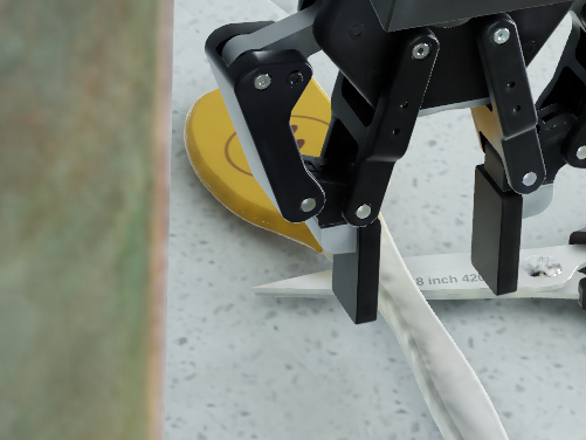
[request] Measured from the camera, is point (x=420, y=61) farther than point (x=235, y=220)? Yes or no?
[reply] no
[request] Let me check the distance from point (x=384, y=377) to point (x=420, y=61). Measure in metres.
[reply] approximately 0.127 m
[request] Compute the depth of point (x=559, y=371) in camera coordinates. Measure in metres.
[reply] approximately 1.000 m
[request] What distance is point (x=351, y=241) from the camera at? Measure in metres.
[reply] approximately 0.950 m
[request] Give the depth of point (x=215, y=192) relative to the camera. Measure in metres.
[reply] approximately 1.065 m
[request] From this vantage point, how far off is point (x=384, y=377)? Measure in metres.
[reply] approximately 0.994 m
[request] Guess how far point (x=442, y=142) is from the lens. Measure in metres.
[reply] approximately 1.110 m
